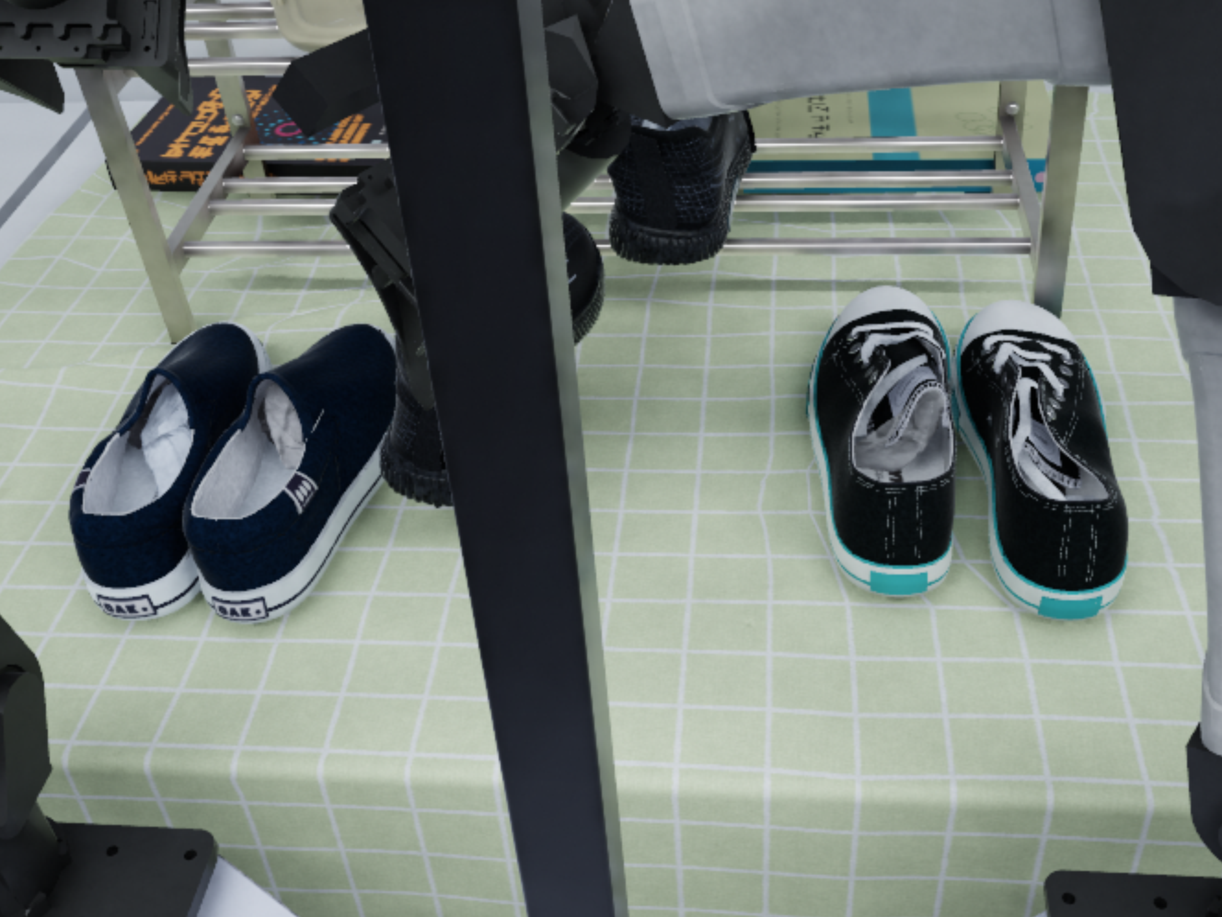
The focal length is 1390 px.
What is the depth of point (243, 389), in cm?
93.7
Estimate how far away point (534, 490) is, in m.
0.342
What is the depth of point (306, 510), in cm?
82.8
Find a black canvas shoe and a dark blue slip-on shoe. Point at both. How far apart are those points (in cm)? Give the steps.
Black canvas shoe: at (1024, 444), depth ≈ 82.0 cm
Dark blue slip-on shoe: at (313, 463), depth ≈ 84.4 cm
Offset across the image ≈ 42.4 cm
Depth offset = 84.4 - 82.0 = 2.4 cm
Total distance = sqrt(offset across the image^2 + depth offset^2) = sqrt(42.4^2 + 2.4^2) = 42.5 cm
